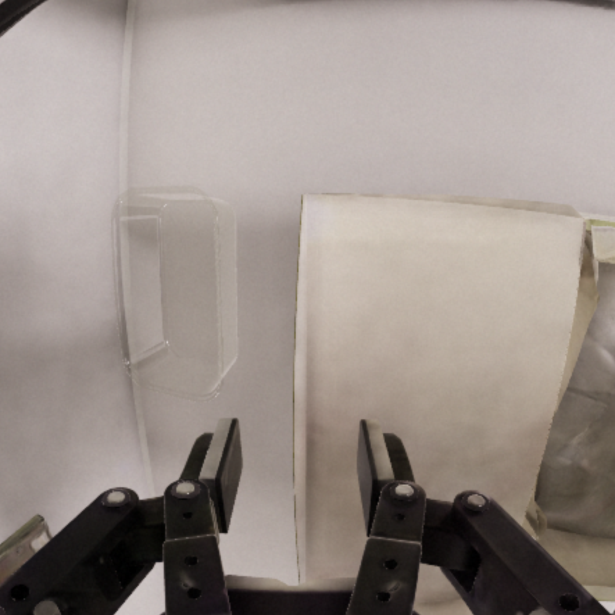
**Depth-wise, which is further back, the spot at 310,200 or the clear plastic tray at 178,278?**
The clear plastic tray at 178,278.

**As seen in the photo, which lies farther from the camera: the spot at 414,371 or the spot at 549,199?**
The spot at 549,199.

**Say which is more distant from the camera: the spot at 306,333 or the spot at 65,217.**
The spot at 65,217.

